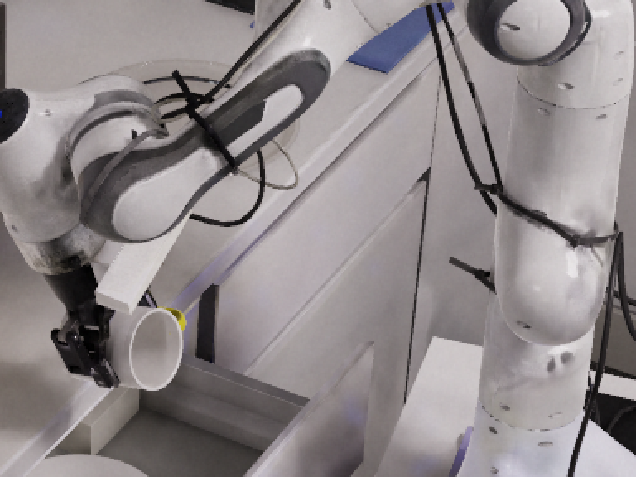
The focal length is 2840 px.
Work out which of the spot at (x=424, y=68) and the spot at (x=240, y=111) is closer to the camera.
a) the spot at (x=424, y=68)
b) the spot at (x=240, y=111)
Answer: b
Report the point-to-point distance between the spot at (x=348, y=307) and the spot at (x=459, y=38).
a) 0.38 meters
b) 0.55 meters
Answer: a
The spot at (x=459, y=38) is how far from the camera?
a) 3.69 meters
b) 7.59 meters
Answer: a
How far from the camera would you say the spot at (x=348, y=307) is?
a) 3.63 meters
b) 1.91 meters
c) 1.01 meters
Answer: a
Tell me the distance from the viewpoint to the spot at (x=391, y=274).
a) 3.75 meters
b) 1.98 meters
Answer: a
